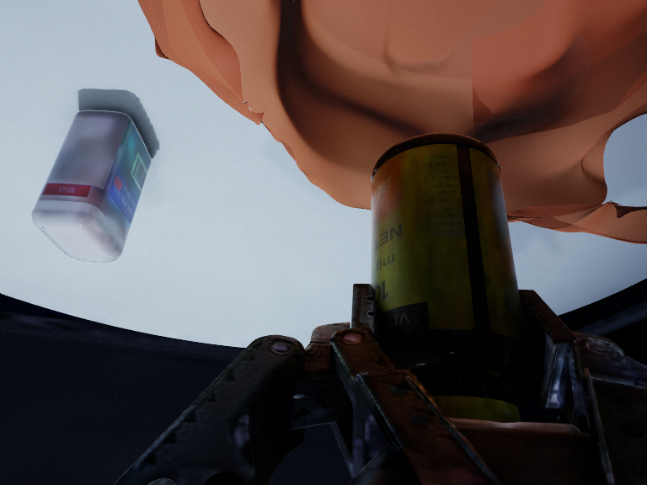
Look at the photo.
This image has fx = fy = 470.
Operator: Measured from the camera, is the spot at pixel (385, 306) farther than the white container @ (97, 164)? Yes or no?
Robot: No.
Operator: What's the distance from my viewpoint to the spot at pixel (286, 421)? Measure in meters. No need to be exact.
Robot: It's about 0.12 meters away.
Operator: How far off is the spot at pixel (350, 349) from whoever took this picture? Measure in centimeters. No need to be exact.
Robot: I'd estimate 12 centimeters.
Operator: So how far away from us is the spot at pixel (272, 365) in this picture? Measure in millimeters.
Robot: Roughly 109 millimeters from the viewpoint.
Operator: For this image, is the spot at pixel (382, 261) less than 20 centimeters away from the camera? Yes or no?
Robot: Yes.
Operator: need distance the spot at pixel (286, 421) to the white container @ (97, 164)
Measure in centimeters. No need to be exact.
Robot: About 25 centimeters apart.
